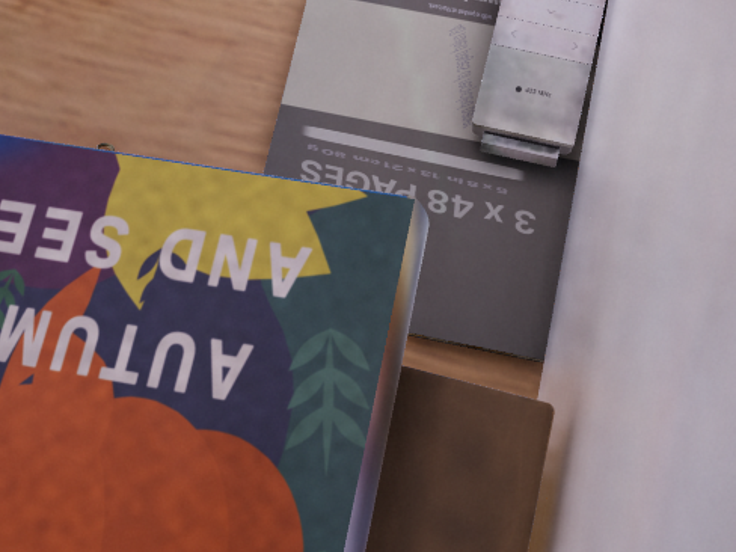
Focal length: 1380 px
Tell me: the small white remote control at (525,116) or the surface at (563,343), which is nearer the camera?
surface at (563,343)
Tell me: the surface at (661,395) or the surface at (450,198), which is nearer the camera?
surface at (661,395)
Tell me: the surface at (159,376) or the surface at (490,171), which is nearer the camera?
surface at (159,376)
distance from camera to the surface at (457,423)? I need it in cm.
37.5
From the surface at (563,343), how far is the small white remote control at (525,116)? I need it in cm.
13.6
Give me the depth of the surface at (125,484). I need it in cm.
33.1
